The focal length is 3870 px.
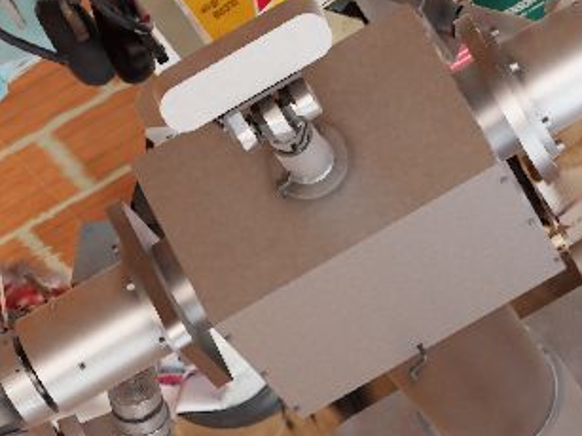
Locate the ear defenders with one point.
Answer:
[118, 16]

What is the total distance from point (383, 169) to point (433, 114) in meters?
0.063

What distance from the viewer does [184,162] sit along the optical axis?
3.338 m

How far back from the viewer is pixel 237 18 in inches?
158.00

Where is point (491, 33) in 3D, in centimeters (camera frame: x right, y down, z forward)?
(17.5, -16.1, 336.7)

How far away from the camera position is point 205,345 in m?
3.381

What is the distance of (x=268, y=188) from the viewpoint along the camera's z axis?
130.27 inches

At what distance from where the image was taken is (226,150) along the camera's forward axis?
3331mm

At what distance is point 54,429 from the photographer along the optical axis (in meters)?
3.704

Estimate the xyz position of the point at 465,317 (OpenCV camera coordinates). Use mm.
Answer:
(159, 91, 3515)

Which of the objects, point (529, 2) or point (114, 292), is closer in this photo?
point (114, 292)

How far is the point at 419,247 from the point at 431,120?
0.388 feet

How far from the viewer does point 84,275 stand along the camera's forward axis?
3807 millimetres

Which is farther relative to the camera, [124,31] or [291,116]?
[124,31]

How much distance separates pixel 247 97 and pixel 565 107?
32.3cm

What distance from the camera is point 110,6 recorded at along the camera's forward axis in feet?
12.367

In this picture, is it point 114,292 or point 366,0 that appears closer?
point 114,292

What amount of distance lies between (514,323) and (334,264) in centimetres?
51.6
